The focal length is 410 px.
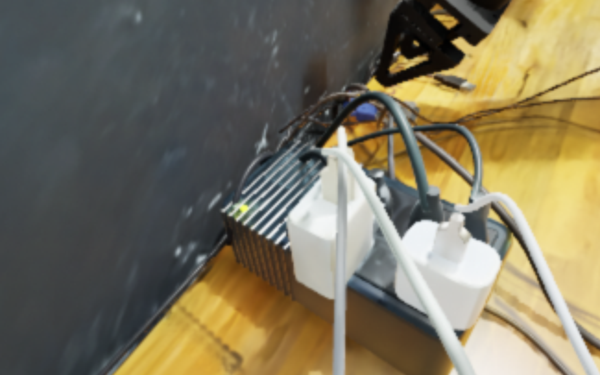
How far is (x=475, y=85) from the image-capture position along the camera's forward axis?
485 mm

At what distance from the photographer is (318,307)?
0.953 feet

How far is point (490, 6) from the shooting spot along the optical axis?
325 mm

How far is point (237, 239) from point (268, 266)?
0.103 feet

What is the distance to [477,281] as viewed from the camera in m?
0.196

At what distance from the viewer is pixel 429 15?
33.2 centimetres

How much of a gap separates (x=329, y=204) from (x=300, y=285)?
95 millimetres

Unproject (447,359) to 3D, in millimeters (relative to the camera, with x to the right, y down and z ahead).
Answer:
(77, 92, 237)

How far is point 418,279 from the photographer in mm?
100

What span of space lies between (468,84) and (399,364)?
0.343 metres

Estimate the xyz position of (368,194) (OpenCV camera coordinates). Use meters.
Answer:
(0.018, 0.002, 0.121)

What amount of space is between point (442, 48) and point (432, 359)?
22.6 cm

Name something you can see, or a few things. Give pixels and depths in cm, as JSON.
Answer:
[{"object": "white charger", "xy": [320, 222], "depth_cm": 20.6}]

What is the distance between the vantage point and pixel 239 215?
28.8 centimetres

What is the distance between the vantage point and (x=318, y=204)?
21.4cm
